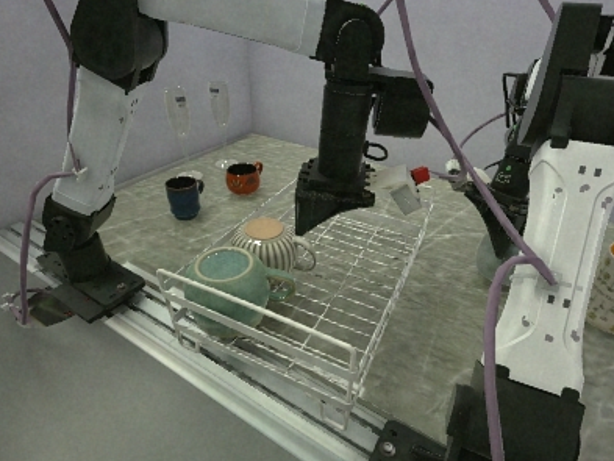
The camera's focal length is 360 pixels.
Please tell me the depth of the small dark blue cup at (185,210) as seen from the camera. (Unit: mm)
759 millimetres
What depth would a depth sensor at the camera report for the white wire dish rack at (202,310) in mm?
416 millimetres
How far off is the clear stemmed glass at (180,127) from whoever took this picture in mm?
870 millimetres
how far is it the red-orange cup at (242,172) to the small dark blue cup at (185,210)
(Unit: mm)
210 millimetres
What distance is the red-orange cup at (242,172) from the camera at in mm?
916 millimetres
What's the distance from my viewpoint to the surface at (108,53) in mm?
372 millimetres
